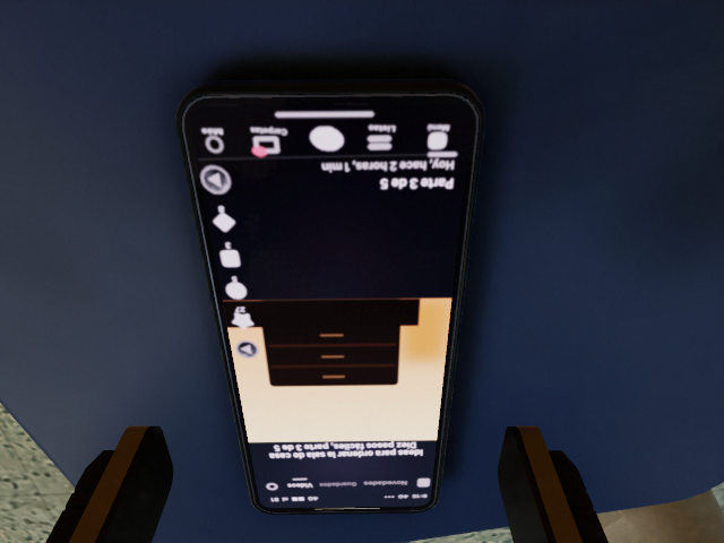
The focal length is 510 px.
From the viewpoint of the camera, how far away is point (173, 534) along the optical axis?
0.23 metres

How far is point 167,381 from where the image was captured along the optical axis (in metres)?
0.18

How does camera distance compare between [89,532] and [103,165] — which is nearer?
[89,532]

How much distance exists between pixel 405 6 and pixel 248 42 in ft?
0.13

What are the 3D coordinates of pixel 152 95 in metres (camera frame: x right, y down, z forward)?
(-0.054, -0.045, 0.130)

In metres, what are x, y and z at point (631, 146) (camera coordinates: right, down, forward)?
(0.074, -0.034, 0.139)

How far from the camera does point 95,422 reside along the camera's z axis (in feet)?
0.63

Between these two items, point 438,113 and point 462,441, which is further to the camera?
point 462,441

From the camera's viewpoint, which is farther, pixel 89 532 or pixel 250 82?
pixel 250 82

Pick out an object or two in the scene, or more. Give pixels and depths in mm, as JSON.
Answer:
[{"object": "black smartphone", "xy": [310, 361], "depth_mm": 164}]

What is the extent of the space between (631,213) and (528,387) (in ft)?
0.24

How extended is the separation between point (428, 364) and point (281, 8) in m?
0.11

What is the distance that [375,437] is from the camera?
0.602ft

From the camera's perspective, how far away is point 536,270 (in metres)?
0.16

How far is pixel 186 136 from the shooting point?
4.93 inches

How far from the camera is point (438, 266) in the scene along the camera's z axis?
14.6cm

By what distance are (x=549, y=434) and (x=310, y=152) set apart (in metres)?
0.15

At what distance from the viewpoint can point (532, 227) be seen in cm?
15.1
